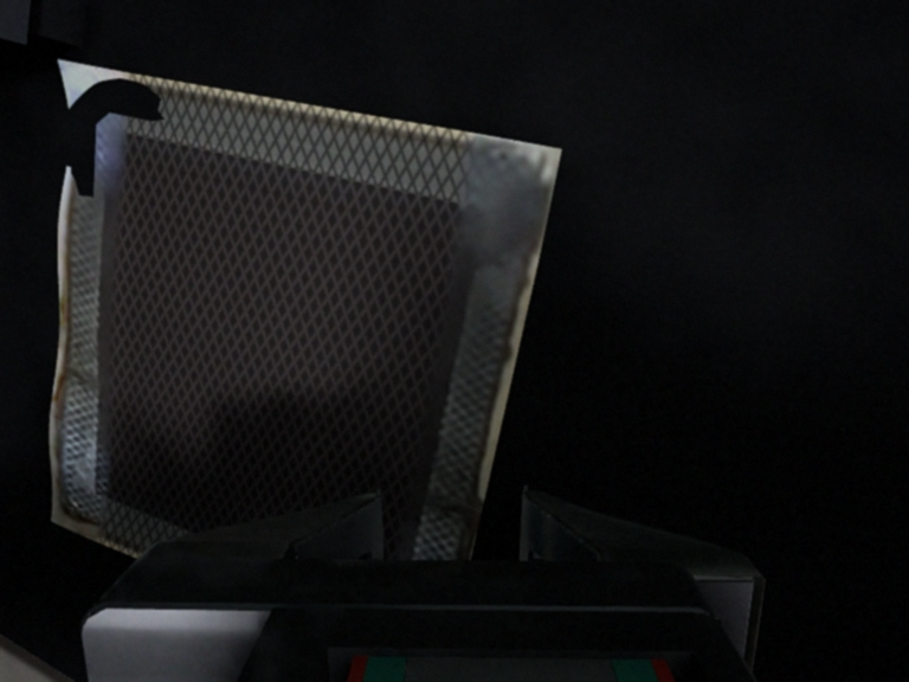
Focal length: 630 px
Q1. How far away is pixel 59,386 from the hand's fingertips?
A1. 137 millimeters

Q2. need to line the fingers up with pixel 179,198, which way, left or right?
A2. Left

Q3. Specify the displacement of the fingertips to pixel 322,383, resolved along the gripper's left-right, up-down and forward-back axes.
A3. Left 35 millimeters; up 26 millimeters; forward 26 millimeters

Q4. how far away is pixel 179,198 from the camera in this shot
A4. 175 millimeters

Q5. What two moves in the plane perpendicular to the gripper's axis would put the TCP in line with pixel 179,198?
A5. Left 75 millimeters; up 75 millimeters

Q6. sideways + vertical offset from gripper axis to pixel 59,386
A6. Left 125 millimeters; up 17 millimeters

